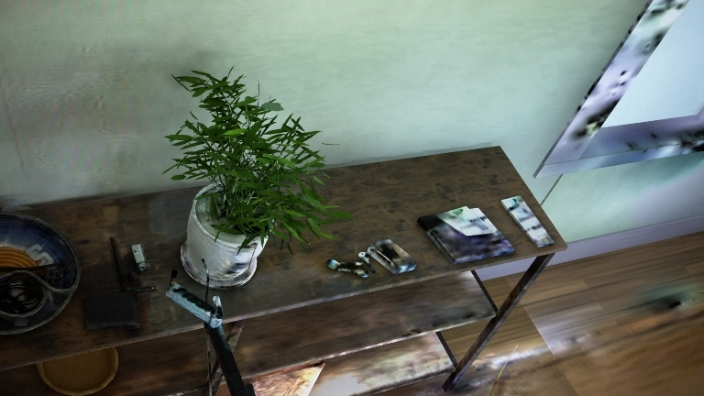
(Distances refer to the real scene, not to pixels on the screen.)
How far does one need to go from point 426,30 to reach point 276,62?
363mm

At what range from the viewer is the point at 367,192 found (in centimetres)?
233.0

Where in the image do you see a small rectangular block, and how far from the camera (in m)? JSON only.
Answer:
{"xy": [403, 260], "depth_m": 2.176}

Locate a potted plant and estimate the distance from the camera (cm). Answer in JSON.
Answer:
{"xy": [229, 206], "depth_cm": 190.3}

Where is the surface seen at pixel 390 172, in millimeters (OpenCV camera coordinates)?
(97, -64, 2401)

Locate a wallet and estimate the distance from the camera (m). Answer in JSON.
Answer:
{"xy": [127, 305], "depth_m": 1.878}

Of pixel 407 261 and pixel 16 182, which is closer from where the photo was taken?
pixel 16 182

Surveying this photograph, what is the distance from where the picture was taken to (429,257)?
2.251 meters

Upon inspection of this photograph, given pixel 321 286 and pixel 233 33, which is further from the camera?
pixel 321 286

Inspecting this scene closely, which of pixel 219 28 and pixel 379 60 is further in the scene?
pixel 379 60

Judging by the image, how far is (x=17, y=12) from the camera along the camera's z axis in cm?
160.5

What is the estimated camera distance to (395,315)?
2.536 meters

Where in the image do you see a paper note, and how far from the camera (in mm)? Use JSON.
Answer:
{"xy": [470, 222], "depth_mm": 2341}

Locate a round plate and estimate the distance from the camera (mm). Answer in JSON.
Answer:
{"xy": [12, 251], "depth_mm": 1891}

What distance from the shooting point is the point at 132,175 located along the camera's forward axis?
2067mm

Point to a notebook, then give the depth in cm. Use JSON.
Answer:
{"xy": [459, 254], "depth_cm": 226.2}

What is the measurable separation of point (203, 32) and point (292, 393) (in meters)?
1.078

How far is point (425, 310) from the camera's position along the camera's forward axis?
2581 millimetres

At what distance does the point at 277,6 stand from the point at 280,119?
344 mm

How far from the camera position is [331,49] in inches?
79.65

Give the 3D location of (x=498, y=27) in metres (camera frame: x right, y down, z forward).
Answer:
(0.343, -0.401, 2.216)

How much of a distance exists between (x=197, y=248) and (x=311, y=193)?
33.5 centimetres

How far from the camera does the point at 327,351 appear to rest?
7.850 ft
